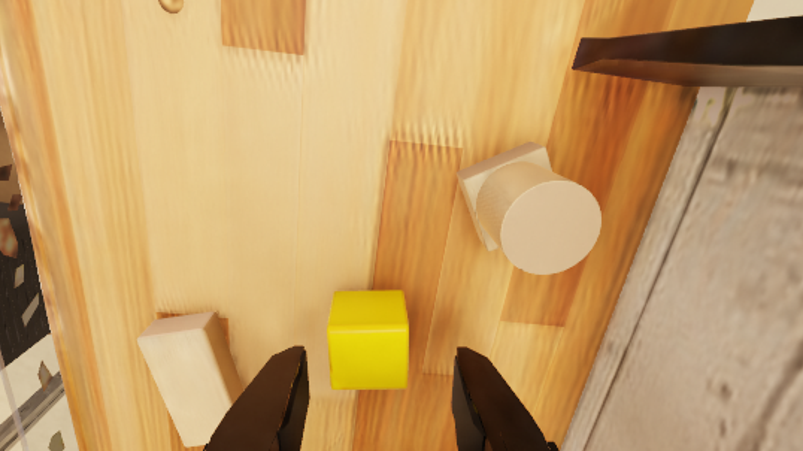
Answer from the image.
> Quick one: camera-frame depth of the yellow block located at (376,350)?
About 14.6 cm.
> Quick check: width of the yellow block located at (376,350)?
About 3.0 cm.
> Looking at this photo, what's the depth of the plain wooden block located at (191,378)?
About 16.7 cm.
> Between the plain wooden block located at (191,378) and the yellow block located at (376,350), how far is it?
About 8.3 cm.
